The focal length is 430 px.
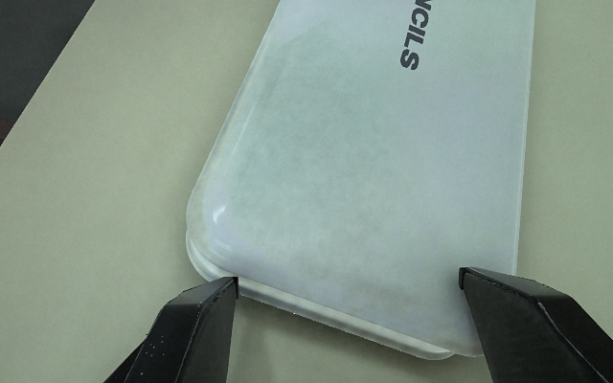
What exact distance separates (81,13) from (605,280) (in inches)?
47.99

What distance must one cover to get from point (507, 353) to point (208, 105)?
0.374ft

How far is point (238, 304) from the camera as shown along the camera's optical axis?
121mm

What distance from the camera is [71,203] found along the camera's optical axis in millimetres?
124

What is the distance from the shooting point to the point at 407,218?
0.109m

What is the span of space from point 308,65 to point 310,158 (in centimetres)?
2.9

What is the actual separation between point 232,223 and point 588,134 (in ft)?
0.520

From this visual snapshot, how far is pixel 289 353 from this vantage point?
11.8cm

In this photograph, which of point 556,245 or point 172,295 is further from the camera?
point 556,245

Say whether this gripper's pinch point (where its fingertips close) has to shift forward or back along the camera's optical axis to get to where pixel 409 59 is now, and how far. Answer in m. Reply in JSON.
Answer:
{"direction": "forward", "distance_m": 0.025}

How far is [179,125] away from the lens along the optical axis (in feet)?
0.463

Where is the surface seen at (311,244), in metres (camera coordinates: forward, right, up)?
(0.100, 0.001, -0.012)

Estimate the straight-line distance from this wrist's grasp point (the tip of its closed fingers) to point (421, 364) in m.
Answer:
0.041

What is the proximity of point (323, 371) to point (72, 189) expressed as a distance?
89 millimetres

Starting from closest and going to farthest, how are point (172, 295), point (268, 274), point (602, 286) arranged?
point (268, 274)
point (172, 295)
point (602, 286)

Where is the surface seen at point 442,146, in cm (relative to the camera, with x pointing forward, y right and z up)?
(12.0, 3.8, 1.3)

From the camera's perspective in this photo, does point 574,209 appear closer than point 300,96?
No

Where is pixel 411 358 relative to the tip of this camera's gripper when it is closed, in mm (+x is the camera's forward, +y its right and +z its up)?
(20, 20, -27)

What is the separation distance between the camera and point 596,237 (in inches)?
6.12

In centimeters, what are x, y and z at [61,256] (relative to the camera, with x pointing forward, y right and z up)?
(11.7, -6.7, -1.8)

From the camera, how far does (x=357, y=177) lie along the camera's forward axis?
11.0 cm

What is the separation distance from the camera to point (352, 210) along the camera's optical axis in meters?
0.106

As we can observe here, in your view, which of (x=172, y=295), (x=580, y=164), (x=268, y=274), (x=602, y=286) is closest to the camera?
(x=268, y=274)

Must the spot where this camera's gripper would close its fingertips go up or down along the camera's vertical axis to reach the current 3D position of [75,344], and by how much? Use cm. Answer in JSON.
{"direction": "down", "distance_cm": 1.7}

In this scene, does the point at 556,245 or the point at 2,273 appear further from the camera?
the point at 556,245

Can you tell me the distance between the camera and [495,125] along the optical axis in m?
0.129

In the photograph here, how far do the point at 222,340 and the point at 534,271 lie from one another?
110 millimetres
